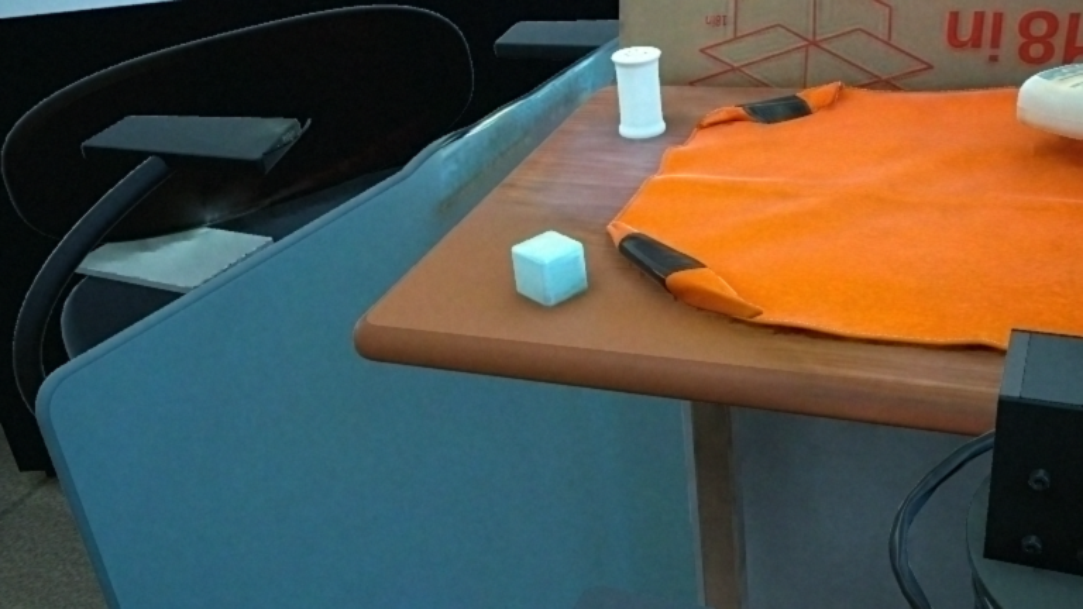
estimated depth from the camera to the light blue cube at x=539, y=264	54 centimetres
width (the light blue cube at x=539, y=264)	3 centimetres
